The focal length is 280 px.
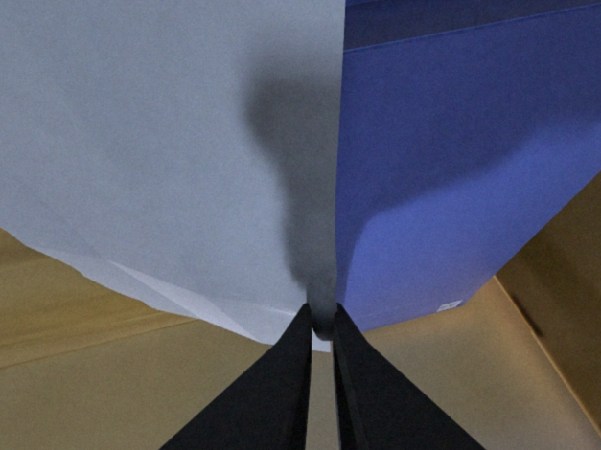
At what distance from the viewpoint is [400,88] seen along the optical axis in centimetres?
9.1

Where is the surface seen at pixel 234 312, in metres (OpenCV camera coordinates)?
(-0.041, 0.056, 0.177)

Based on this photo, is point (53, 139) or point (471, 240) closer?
point (53, 139)

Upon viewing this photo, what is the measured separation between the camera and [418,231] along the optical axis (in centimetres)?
16.8

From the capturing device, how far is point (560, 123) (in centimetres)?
11.8

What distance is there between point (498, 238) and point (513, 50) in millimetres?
155

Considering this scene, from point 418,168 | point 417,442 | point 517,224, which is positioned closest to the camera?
point 417,442

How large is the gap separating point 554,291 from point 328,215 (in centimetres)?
30.6

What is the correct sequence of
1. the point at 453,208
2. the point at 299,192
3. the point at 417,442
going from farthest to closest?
the point at 453,208
the point at 299,192
the point at 417,442

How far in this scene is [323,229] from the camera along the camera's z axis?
0.089m

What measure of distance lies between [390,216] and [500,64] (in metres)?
0.079

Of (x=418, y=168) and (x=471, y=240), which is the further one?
(x=471, y=240)

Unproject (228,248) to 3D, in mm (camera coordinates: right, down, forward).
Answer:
(-28, 9, 110)

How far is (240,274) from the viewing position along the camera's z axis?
0.409 ft

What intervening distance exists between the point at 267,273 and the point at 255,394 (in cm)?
6.1

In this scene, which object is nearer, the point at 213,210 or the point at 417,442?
the point at 417,442

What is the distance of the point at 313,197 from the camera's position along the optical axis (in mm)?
82

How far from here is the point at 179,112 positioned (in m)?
0.069

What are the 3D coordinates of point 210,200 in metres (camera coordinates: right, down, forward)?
(-0.029, -0.008, 0.091)

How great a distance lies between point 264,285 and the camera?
0.410 ft

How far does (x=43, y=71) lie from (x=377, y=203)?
12.3 centimetres

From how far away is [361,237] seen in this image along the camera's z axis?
0.526 ft

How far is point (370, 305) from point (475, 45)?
0.222 metres
